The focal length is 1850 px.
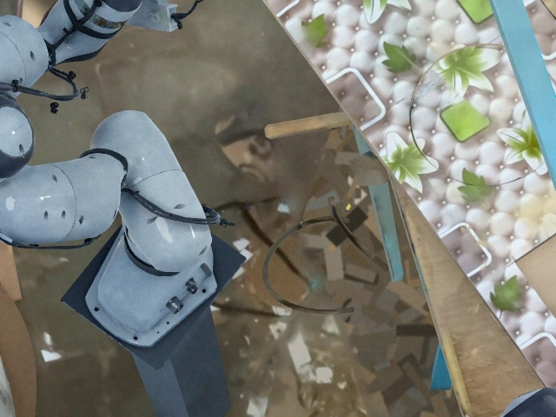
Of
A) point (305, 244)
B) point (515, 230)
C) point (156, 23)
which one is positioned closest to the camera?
point (156, 23)

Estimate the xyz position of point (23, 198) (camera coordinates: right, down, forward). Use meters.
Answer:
(-0.339, -0.013, 2.468)

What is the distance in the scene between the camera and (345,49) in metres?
3.12

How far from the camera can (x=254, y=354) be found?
400.1cm

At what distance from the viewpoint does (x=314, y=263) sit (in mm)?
4059

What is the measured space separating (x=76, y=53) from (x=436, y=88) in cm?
65.6

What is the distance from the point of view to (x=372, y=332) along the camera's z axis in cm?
396.9

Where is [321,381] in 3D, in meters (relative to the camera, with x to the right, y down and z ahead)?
(0.092, 0.369, 3.947)

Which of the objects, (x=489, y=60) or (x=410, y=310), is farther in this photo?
(x=410, y=310)

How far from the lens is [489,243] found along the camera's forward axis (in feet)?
9.86

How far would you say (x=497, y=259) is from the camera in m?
3.00

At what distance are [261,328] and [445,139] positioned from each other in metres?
1.07

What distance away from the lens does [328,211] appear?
409.6 cm

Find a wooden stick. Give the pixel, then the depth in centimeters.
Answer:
[281, 130], 327.7 centimeters

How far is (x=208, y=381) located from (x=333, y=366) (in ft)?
1.50

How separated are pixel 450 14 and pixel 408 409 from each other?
1.05 meters

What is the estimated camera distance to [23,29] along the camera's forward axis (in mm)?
2541

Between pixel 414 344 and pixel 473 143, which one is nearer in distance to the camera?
pixel 473 143
